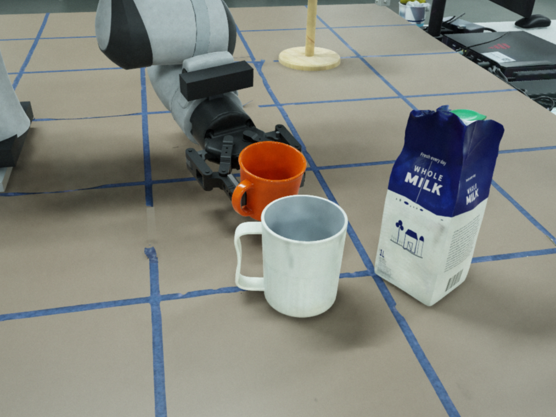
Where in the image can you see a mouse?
(540, 20)

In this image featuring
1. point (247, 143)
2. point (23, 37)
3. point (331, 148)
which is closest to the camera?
point (247, 143)

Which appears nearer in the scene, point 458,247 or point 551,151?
point 458,247

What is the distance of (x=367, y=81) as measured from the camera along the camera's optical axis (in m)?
1.126

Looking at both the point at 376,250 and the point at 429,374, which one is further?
the point at 376,250

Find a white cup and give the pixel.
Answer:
(297, 238)

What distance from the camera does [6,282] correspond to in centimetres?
59.1

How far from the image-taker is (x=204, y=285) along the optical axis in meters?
0.595

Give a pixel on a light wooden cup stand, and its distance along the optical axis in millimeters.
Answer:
(307,54), 1210 millimeters

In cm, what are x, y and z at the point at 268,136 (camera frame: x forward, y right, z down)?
(72.3, -1.3, -9.4)

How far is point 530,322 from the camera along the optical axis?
22.02 inches

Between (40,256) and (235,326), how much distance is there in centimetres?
24.9

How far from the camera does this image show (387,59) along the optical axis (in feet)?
4.087

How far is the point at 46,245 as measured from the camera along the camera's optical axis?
64.7 cm

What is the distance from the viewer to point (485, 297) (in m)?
0.590

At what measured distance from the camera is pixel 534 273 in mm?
625

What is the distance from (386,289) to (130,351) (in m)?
0.268

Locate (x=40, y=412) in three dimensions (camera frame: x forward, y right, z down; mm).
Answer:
(458, -195, 168)

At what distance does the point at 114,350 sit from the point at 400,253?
0.969 feet

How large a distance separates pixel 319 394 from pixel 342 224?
160 millimetres

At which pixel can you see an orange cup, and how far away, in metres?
[258, 163], 0.667 metres
